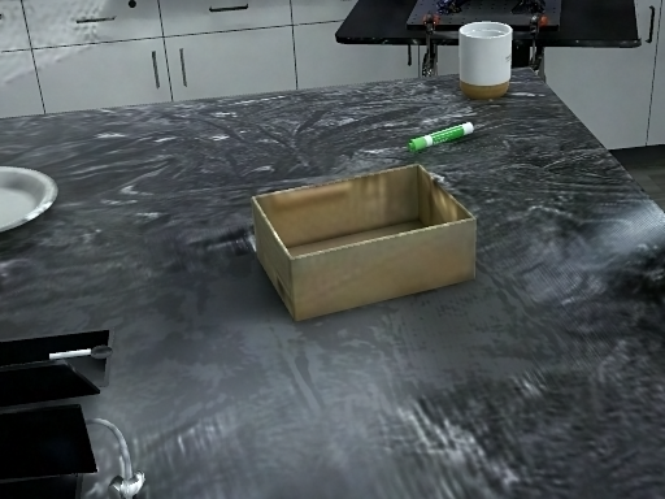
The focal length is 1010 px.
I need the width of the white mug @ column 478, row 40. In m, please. 0.09 m.
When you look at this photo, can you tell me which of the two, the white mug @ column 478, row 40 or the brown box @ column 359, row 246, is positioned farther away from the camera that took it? The white mug.
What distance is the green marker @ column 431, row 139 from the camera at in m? 1.56 m.
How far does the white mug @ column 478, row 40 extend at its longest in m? 0.14 m.
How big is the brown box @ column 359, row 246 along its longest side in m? 0.27 m.
